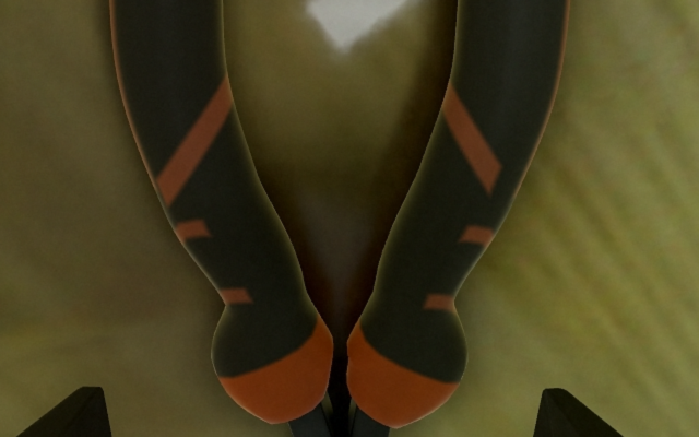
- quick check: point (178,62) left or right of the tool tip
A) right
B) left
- B
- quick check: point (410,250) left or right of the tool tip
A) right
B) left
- A
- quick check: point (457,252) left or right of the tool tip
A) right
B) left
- A
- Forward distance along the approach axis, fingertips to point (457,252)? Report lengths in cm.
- 1.5 cm
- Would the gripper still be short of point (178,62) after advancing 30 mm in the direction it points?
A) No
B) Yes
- A
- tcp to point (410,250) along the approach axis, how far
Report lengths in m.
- 0.017 m
